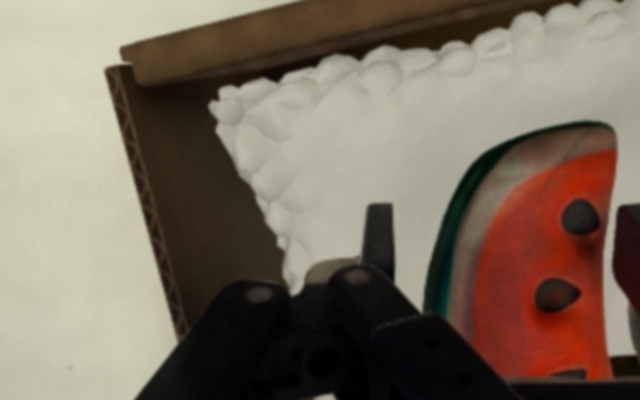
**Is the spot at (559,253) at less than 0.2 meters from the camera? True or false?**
True

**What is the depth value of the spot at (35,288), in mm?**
262 millimeters

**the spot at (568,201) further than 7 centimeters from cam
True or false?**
True

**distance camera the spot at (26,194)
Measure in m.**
0.253 meters

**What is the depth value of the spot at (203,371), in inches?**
3.8 inches

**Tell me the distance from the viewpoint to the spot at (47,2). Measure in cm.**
23.4 centimeters

